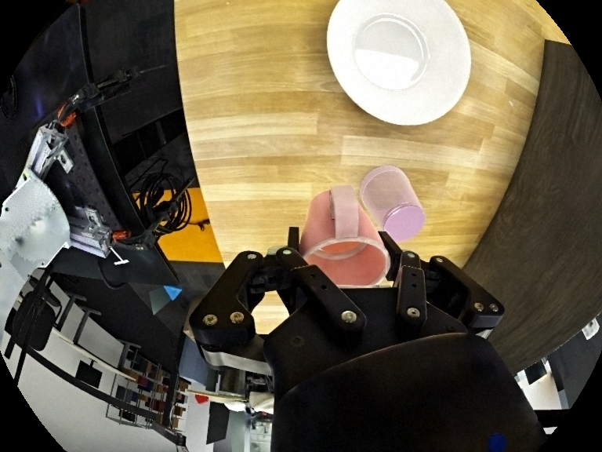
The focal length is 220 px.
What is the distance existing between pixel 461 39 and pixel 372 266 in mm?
252

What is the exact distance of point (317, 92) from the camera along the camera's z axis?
0.730 feet

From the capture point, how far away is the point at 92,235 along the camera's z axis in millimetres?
287

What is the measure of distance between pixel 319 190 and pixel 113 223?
378 millimetres

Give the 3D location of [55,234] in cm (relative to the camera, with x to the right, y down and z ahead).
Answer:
(-42.2, 1.4, 21.8)

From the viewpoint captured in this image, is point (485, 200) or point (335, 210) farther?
point (485, 200)

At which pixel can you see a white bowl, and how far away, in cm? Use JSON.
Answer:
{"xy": [408, 46], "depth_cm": 17.4}

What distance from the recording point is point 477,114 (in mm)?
222

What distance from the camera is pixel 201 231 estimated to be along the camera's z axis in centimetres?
130.0

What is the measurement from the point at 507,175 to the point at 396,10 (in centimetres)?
33.8

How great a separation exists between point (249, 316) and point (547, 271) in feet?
1.431

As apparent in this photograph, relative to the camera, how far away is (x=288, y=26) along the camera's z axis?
0.561 feet

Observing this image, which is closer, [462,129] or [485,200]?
[462,129]

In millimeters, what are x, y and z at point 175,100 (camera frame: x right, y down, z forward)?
(-570, -567, 797)

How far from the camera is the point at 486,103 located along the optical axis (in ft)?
0.684

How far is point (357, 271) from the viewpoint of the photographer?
0.169m

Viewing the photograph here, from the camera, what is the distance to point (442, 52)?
0.531ft

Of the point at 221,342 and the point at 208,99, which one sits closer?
the point at 221,342

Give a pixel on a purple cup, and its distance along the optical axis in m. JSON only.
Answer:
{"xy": [381, 183], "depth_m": 0.263}
